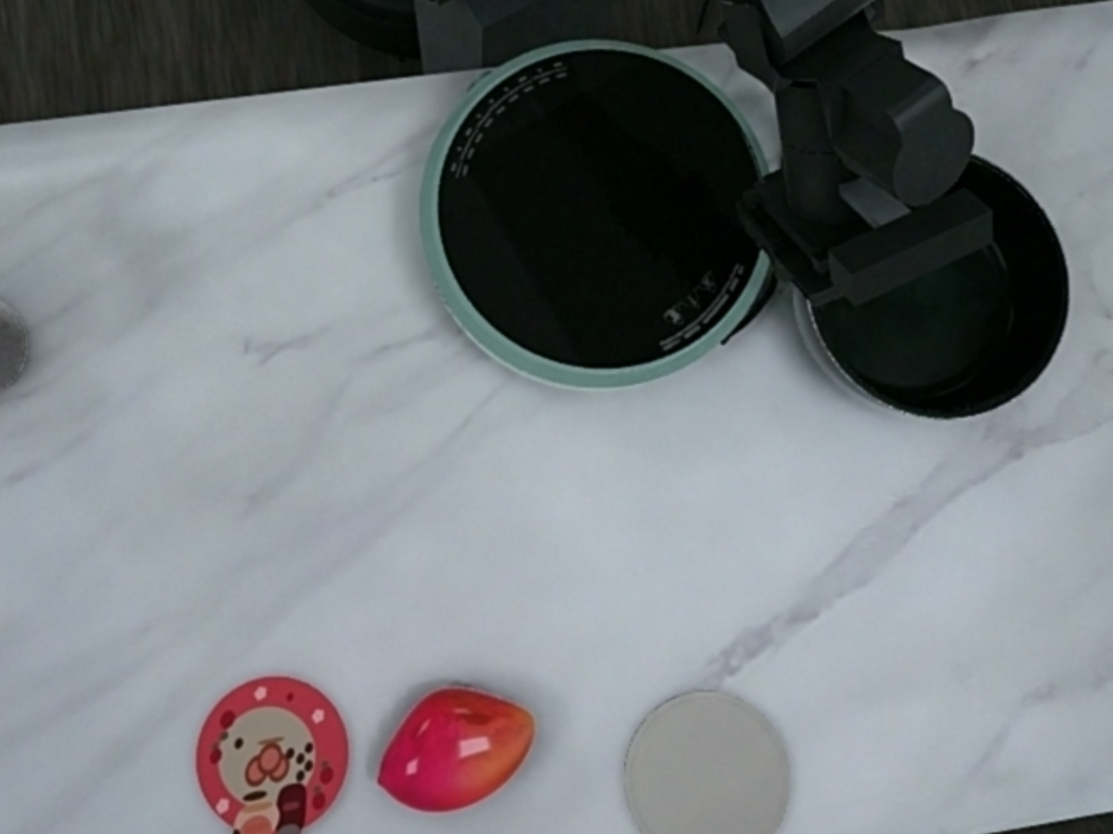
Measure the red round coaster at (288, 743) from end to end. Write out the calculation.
Physical size ≈ 11.2 cm
Edges: (213, 811), (330, 702)
Apparent size = √((330 − 213)² + (811 − 702)²) = 160 px
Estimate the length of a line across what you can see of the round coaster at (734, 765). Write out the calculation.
Physical size ≈ 12.3 cm
Edges: (624, 779), (789, 779)
Apparent size = 789 − 624 = 165 px
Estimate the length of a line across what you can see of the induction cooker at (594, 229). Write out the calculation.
Physical size ≈ 26.5 cm
Edges: (594, 41), (594, 390)
Apparent size = 390 − 41 = 349 px
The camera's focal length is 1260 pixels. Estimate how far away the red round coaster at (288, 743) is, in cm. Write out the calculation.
Distance from the camera = focal length × physical size ÷ apparent size = 1260 × 11.2 ÷ 160 = 88.2 cm
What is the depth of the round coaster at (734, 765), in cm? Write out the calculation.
Distance from the camera = focal length × physical size ÷ apparent size = 1260 × 12.3 ÷ 165 = 93.9 cm
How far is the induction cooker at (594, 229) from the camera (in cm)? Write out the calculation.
Distance from the camera = focal length × physical size ÷ apparent size = 1260 × 26.5 ÷ 349 = 95.7 cm
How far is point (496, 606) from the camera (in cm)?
94.8
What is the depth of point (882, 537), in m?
0.969
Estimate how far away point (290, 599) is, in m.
0.943
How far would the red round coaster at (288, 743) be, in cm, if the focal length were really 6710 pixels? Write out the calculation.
Distance from the camera = focal length × physical size ÷ apparent size = 6710 × 11.2 ÷ 160 = 469.7 cm
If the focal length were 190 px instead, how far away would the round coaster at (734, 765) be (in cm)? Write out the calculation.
Distance from the camera = focal length × physical size ÷ apparent size = 190 × 12.3 ÷ 165 = 14.2 cm
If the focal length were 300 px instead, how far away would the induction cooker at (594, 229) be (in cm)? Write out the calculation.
Distance from the camera = focal length × physical size ÷ apparent size = 300 × 26.5 ÷ 349 = 22.8 cm
